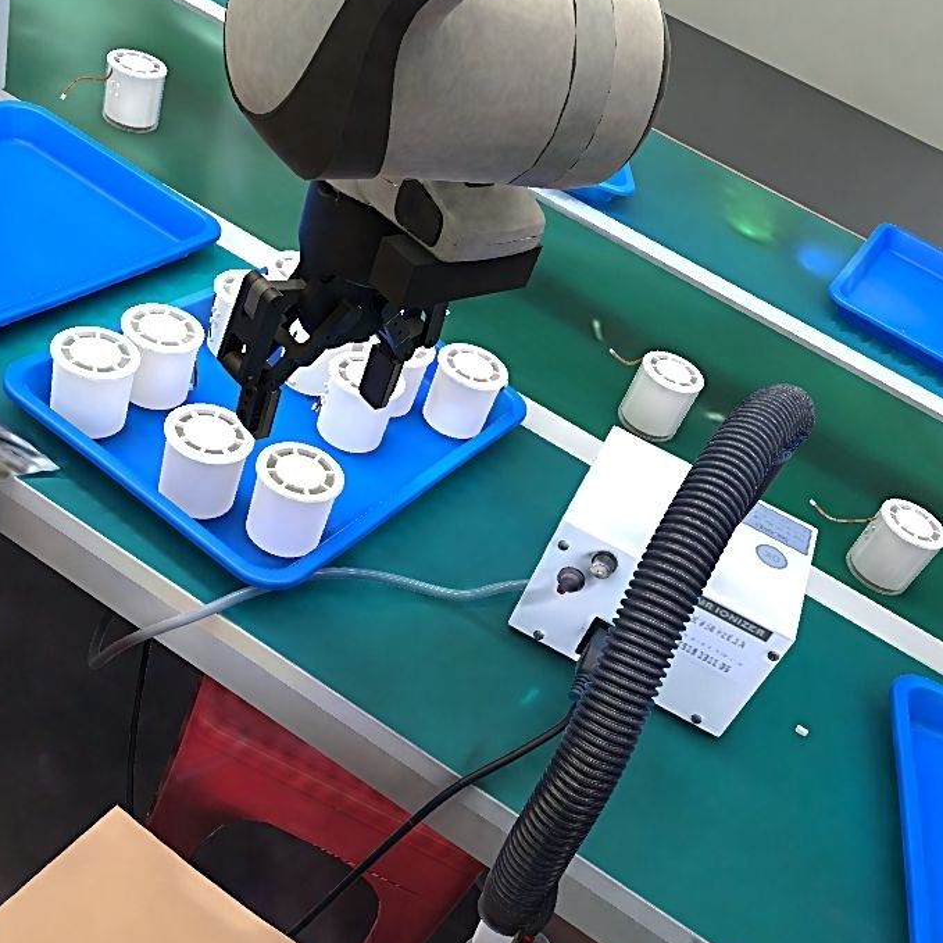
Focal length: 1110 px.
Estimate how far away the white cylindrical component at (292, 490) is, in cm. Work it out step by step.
Physical size ≈ 7.5 cm
Edge pixels: (266, 551), (311, 446)
Size in pixels = √((311 − 266)² + (551 − 446)²) = 114 px
Distance from the camera = focal length × physical size ÷ size in pixels = 1110 × 7.5 ÷ 114 = 73.0 cm
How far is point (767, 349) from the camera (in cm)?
119.3
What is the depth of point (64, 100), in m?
1.11
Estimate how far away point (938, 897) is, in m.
0.69
